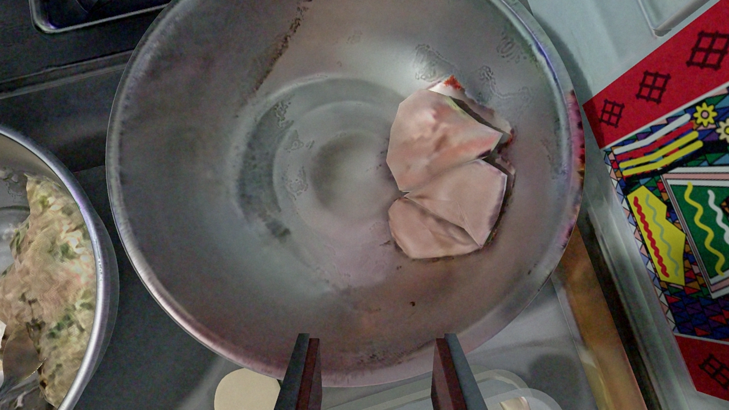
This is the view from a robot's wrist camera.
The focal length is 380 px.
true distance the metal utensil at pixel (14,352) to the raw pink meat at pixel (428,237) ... 33.0 centimetres
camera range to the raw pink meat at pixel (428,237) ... 31.7 centimetres
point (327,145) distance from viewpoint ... 35.1 centimetres
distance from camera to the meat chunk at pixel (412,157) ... 30.8 centimetres
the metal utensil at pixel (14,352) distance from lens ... 28.8 centimetres
